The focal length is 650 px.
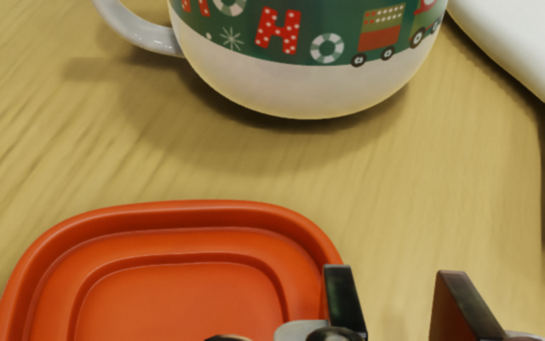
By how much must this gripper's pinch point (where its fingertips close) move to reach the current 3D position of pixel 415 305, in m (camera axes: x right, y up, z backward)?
(0.018, -0.012, -0.052)

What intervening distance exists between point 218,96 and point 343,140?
0.06 metres

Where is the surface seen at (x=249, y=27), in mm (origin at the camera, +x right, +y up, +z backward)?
(-8, 50, -229)

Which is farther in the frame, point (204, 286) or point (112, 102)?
point (112, 102)

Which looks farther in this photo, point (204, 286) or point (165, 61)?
point (165, 61)

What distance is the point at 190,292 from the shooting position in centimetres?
21.2

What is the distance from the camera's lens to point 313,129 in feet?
0.92

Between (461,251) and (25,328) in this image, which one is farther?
(461,251)

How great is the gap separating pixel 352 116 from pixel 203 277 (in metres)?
0.11

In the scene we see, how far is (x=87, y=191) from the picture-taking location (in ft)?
0.82

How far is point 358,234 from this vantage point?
0.24 m

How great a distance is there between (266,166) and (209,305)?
0.07 metres

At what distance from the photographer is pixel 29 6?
338 millimetres

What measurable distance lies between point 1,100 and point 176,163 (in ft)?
0.29

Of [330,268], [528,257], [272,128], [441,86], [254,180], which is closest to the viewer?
[330,268]

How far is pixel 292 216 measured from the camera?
227 mm

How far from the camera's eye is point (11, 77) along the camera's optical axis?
297 millimetres

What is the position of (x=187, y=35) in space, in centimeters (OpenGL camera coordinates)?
(-3.3, 5.3, -25.5)

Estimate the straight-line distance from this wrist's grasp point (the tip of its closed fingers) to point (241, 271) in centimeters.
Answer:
6.5

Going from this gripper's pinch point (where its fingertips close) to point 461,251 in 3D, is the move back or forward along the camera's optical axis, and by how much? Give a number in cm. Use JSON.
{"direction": "forward", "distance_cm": 7.0}

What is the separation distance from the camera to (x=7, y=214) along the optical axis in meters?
0.24

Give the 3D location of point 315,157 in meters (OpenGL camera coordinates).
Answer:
(0.018, 0.005, -0.269)

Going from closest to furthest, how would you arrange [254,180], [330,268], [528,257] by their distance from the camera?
1. [330,268]
2. [528,257]
3. [254,180]

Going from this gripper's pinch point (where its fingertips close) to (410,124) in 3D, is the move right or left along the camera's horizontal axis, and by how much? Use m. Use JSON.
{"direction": "right", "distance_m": 0.030}

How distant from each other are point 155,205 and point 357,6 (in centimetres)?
9.7

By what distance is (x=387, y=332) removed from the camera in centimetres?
21.3

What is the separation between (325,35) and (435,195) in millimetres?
79
